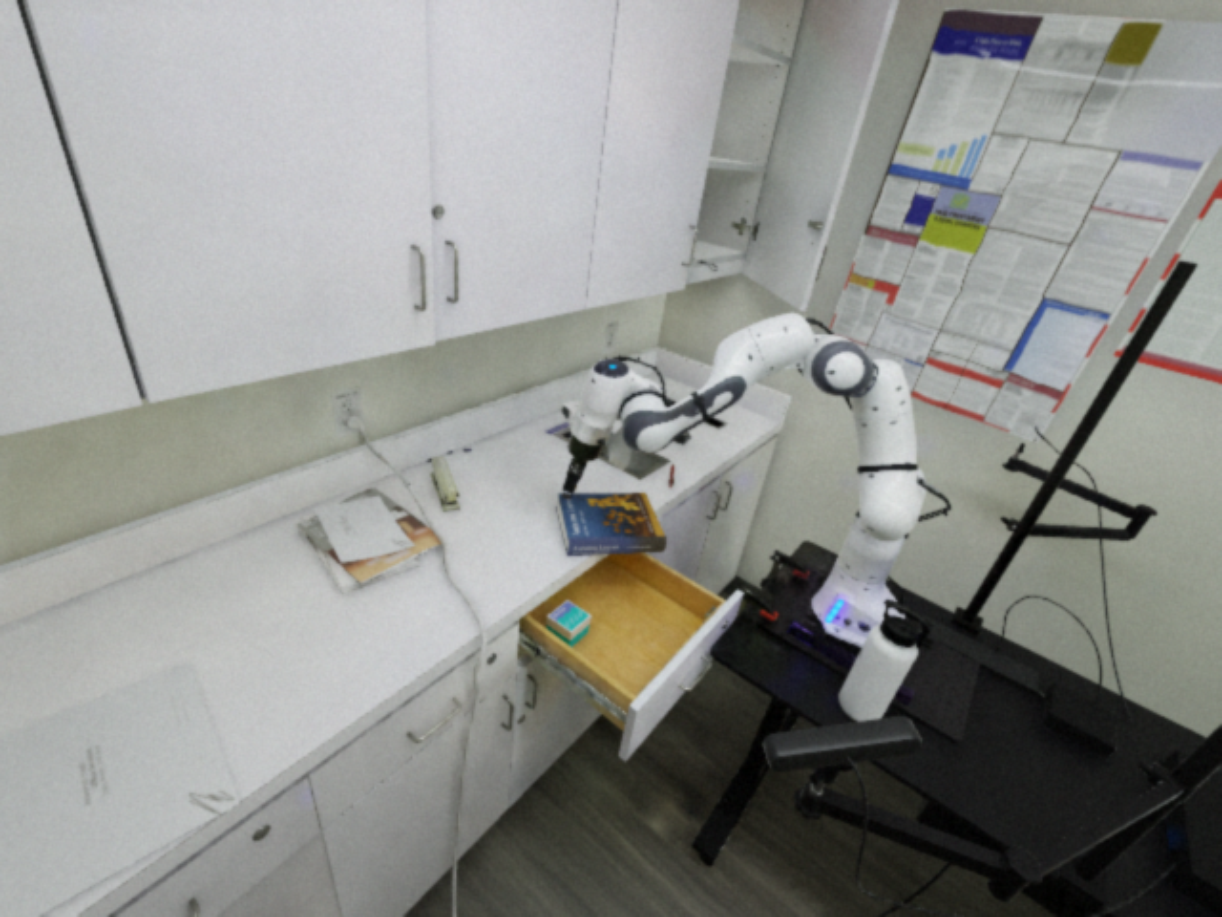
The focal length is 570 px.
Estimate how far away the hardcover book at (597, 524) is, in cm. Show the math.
Physical size ≈ 24.6 cm
Endpoints: (559, 524), (660, 524)
Size in pixels = 660 - 559 = 101 px
Depth = focal length × physical size / size in pixels = 570 × 24.6 / 101 = 138.8 cm
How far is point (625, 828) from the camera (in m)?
1.663
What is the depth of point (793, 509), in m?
2.250
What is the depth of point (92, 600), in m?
1.057
